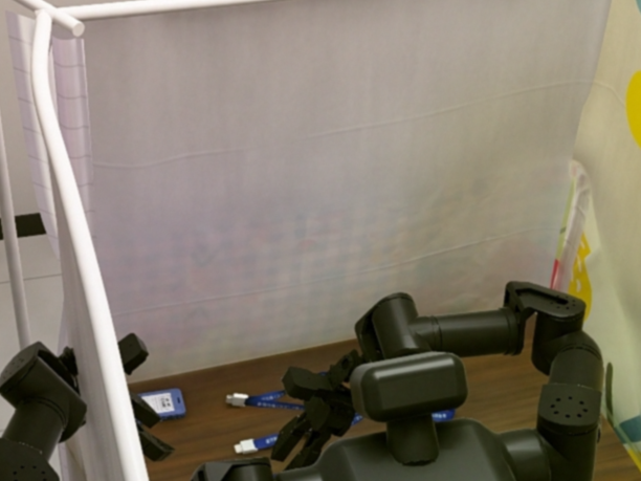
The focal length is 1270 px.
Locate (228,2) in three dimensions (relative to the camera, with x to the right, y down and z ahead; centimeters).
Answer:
(-14.1, -36.6, 194.2)

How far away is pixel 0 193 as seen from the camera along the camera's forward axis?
226.2 cm

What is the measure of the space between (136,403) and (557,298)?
28.15 inches

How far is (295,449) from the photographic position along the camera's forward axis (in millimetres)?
2415

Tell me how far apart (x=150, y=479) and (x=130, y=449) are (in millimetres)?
1139

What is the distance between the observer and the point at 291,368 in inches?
81.98

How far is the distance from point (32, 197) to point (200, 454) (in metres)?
1.767

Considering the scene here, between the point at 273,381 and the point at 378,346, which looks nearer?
the point at 378,346

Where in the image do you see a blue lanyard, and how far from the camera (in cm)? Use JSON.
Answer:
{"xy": [266, 398], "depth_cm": 250.3}

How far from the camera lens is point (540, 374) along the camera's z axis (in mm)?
2599

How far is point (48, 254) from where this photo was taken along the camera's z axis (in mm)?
3952

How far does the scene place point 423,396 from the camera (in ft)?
5.614

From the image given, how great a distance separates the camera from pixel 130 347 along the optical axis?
77.63 inches

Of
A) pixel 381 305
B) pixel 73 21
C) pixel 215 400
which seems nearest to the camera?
pixel 73 21

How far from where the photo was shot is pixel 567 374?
194.2 centimetres

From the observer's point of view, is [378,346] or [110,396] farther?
[378,346]

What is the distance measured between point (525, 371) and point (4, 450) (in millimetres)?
1271

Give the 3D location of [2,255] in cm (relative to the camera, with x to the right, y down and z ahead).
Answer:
(-99.1, 4.6, 393.8)
